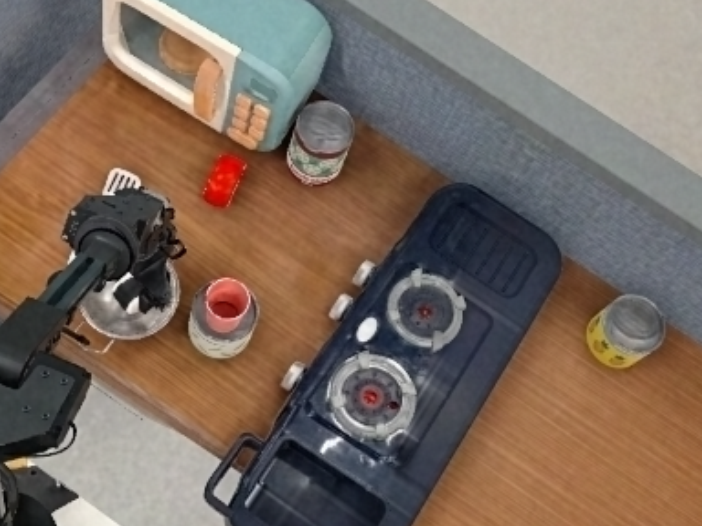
Tell me if the pink cup seen at 231,302 is nearer to the camera than 440 millimeters.
A. Yes
B. No
B

What's the additional depth of pixel 249,324 compared with pixel 90,254?
A. 120 millimeters
B. 25 millimeters
C. 259 millimeters
D. 55 millimeters
C

Guess how far the red toy seen at 216,185 is from the lens.
A. 695 millimeters
B. 1094 millimeters
B

Looking at this photo, what's the depth of pixel 346,340?
A. 1039 millimeters
B. 1459 millimeters
C. 740 millimeters
A

In the actual world, the pink cup seen at 231,302 is how far from pixel 90,254?
A. 555 millimeters
B. 2269 millimeters
C. 274 millimeters
D. 1122 millimeters
C

For this image, determine the depth of the dark blue toy stove seen at 390,457.
A. 496 millimeters
B. 1008 millimeters
B

What depth would a depth sensor at the camera report for pixel 492,247?
A. 1113 millimeters
B. 2056 millimeters
C. 3797 millimeters
A

How far does pixel 607,503 lie from the point of view of this shot?
A. 1683 millimeters
B. 1080 millimeters
B

